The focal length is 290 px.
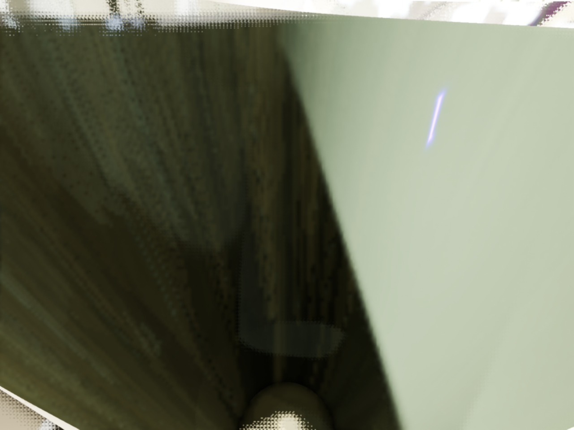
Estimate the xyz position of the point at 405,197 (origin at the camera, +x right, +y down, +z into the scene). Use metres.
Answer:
(0.031, -0.005, 0.076)

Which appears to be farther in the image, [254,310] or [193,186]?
[254,310]

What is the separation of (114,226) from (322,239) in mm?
64

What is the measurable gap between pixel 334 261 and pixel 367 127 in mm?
48

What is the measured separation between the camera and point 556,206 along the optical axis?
0.040 m

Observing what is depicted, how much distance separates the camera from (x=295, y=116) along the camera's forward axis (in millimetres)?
82

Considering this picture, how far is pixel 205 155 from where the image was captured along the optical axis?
0.079 metres

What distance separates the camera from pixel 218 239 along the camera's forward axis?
9.2 cm

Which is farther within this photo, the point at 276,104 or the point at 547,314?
the point at 276,104

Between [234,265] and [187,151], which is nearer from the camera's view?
[187,151]

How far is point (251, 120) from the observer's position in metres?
0.081

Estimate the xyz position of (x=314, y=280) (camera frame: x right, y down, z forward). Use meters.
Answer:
(0.011, 0.025, 0.111)

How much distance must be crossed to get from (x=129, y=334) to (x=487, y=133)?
8.1 centimetres

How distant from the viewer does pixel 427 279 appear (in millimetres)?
73

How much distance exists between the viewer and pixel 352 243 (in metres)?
0.096

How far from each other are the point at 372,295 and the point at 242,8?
0.089m

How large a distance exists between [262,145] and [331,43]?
0.032 m

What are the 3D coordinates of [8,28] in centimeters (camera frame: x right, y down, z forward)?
(-3.8, -2.6, 4.0)

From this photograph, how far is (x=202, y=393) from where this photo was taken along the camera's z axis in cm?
9.6

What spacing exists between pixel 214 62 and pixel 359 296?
3.33 inches

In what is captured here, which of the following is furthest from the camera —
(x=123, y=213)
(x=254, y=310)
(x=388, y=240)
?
(x=254, y=310)

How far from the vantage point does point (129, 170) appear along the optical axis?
63 mm

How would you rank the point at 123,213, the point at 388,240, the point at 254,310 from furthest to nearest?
1. the point at 254,310
2. the point at 388,240
3. the point at 123,213
